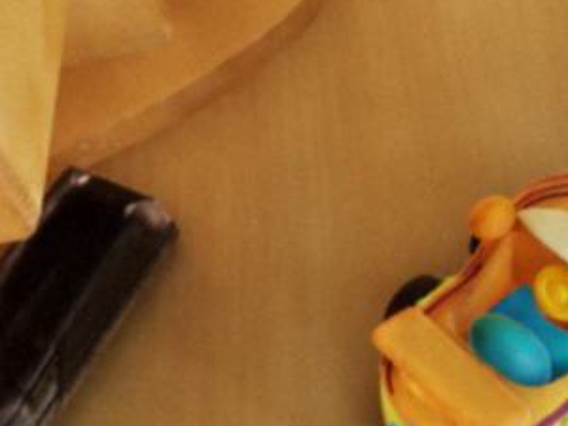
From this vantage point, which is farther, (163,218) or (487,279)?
(163,218)

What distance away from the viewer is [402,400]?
32.7 cm

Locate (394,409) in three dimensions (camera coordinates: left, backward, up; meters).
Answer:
(-0.034, -0.336, -0.060)

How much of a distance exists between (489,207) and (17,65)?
159 millimetres

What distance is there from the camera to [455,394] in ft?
0.996

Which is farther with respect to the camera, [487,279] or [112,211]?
[112,211]

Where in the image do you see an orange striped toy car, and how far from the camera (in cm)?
(514,355), 31.4 cm

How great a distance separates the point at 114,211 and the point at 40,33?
15.2cm

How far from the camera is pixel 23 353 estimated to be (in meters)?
0.386

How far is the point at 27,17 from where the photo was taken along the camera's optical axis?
0.860 ft

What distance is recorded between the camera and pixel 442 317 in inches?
13.11

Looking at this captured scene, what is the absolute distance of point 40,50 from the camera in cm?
26.8

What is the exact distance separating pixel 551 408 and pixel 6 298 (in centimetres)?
19.9

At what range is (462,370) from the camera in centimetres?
31.0

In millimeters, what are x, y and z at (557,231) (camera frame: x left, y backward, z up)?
(-80, -322, -5)

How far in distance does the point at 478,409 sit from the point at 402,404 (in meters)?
0.033

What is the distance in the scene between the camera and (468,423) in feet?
0.980

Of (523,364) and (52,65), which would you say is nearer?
(52,65)
